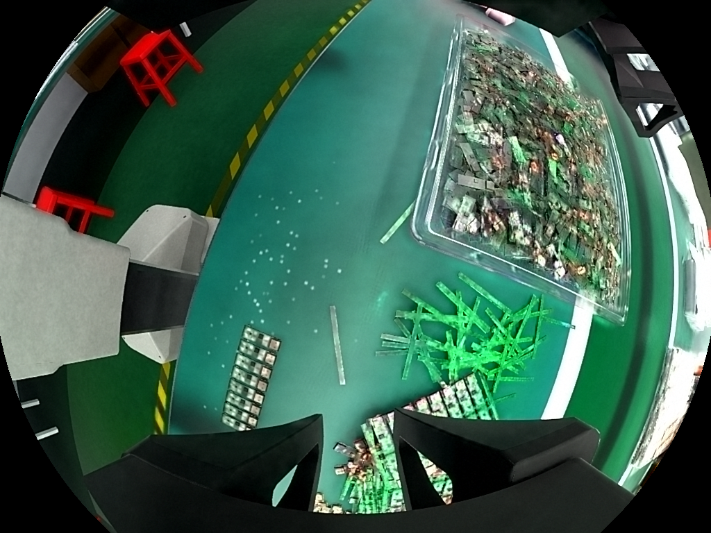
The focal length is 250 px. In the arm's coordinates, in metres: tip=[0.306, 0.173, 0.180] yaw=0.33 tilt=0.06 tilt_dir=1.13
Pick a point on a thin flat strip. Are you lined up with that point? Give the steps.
Thin flat strip: at (340, 374)
Spot straight below the gripper: (352, 367)
Error right in the picture ≈ -0.009 m
Error up in the picture ≈ -0.004 m
Picture right, in the arm's axes = (cos(yaw), sin(yaw)) = (cos(0.33), sin(0.33)) = (0.946, 0.324)
Picture up, in the arm's axes = (-sin(yaw), cos(yaw)) = (-0.324, 0.946)
Move = error right · picture right + error up · picture up = -0.009 · (0.946, 0.324) + (-0.004) · (-0.324, 0.946) = (-0.007, -0.007) m
Goal = tip + move = (0.306, 0.173) + (-0.007, -0.007) = (0.299, 0.166) m
Length of the move = √((-0.007)² + (-0.007)²) = 0.010 m
Lined up (within 0.02 m)? 0.010 < 0.02, so yes
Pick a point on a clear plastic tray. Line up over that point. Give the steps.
Clear plastic tray: at (423, 232)
Spot straight below the gripper: (352, 367)
Error right in the picture ≈ 0.049 m
Error up in the picture ≈ 0.099 m
Picture right, in the arm's axes = (cos(yaw), sin(yaw)) = (cos(0.33), sin(0.33)) = (0.946, 0.324)
Picture up, in the arm's axes = (-sin(yaw), cos(yaw)) = (-0.324, 0.946)
Move = error right · picture right + error up · picture up = 0.049 · (0.946, 0.324) + 0.099 · (-0.324, 0.946) = (0.014, 0.110) m
Goal = tip + move = (0.306, 0.173) + (0.014, 0.110) = (0.320, 0.283) m
Length of the move = √(0.014² + 0.110²) = 0.111 m
Lined up before the move (within 0.02 m)? 0.111 ≥ 0.02, so no
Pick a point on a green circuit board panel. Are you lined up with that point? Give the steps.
Green circuit board panel: at (482, 414)
Spot straight below the gripper: (352, 367)
Error right in the picture ≈ 0.107 m
Error up in the picture ≈ -0.047 m
Picture right, in the arm's axes = (cos(yaw), sin(yaw)) = (cos(0.33), sin(0.33)) = (0.946, 0.324)
Picture up, in the arm's axes = (-sin(yaw), cos(yaw)) = (-0.324, 0.946)
Move = error right · picture right + error up · picture up = 0.107 · (0.946, 0.324) + (-0.047) · (-0.324, 0.946) = (0.116, -0.010) m
Goal = tip + move = (0.306, 0.173) + (0.116, -0.010) = (0.422, 0.163) m
Length of the move = √(0.116² + (-0.010)²) = 0.116 m
Lined up (within 0.02 m)? 0.116 ≥ 0.02, so no
